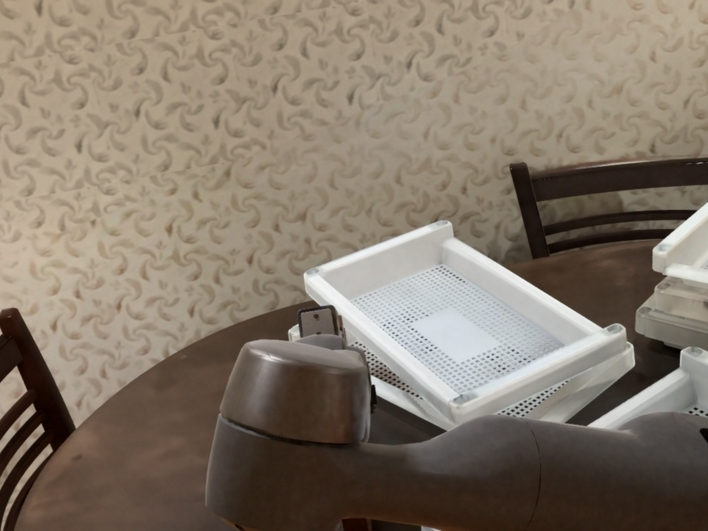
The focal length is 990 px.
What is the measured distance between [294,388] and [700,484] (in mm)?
299

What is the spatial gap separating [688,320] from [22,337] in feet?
3.641

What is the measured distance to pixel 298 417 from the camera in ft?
1.912

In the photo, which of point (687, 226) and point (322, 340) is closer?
point (322, 340)

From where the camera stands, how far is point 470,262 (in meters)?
1.768

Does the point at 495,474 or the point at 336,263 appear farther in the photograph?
the point at 336,263

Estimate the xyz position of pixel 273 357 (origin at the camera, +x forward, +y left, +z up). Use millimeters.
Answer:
(593, 48, -55)

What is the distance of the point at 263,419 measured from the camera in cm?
58.5

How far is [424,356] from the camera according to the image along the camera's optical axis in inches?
62.24

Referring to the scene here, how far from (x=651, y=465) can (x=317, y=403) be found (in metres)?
0.252

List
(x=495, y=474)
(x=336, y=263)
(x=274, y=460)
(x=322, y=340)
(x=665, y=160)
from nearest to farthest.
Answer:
1. (x=274, y=460)
2. (x=495, y=474)
3. (x=322, y=340)
4. (x=336, y=263)
5. (x=665, y=160)

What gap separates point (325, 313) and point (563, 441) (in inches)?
17.11

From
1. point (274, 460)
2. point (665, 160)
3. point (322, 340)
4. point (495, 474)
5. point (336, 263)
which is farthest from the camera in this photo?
point (665, 160)

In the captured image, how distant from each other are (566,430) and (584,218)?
1.364m

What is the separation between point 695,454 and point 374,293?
3.717 feet

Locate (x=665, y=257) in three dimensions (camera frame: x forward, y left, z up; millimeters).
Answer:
(1550, -492, 13)

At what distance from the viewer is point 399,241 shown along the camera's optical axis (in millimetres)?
1796

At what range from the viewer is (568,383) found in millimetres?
1462

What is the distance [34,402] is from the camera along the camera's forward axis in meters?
1.718

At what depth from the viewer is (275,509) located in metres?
0.583

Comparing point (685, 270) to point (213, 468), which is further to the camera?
point (685, 270)

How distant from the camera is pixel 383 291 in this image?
1783 millimetres

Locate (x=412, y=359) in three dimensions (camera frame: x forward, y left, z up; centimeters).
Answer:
(145.4, -8.6, -13.8)
